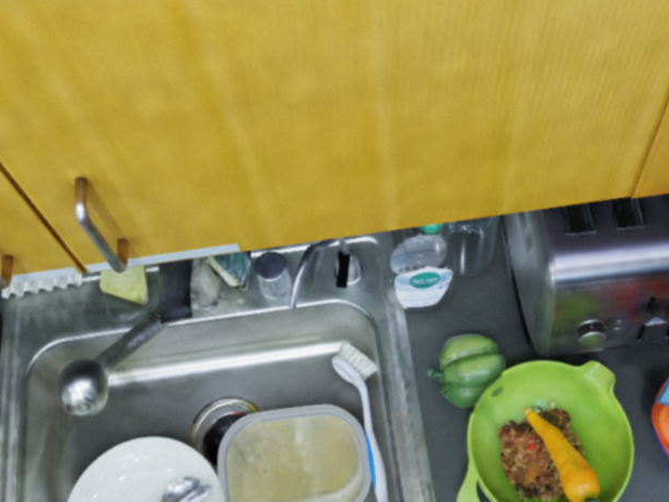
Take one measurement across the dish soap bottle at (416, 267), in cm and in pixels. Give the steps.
Actual span ≈ 8.7 cm
Opposite edges: (385, 267), (456, 267)
Span in the image = 456 − 385 = 71 px
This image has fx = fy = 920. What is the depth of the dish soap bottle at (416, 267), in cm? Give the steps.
Depth = focal length × actual span ÷ span in the image = 920 × 8.7 ÷ 71 = 112.7 cm
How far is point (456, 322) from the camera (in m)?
1.213
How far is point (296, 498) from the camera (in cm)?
120.4
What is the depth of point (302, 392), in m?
1.317
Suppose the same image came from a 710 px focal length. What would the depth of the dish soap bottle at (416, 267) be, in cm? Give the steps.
Depth = focal length × actual span ÷ span in the image = 710 × 8.7 ÷ 71 = 87.0 cm
